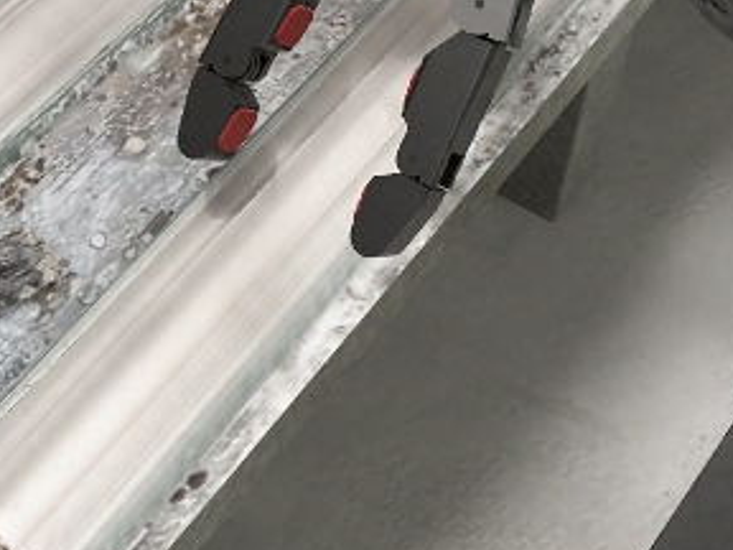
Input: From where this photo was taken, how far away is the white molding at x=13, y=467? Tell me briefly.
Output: About 93.4 centimeters.
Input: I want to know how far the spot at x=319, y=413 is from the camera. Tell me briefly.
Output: Estimated at 200.7 centimeters.
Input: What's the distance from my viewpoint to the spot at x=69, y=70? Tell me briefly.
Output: It's about 115.8 centimeters away.
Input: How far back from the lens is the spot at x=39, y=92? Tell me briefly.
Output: It's 114.2 centimeters away.
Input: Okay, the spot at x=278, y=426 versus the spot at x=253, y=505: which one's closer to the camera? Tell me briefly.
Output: Going with the spot at x=278, y=426.
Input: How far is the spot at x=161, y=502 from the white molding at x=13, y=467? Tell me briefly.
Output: Just about 9.3 centimeters.
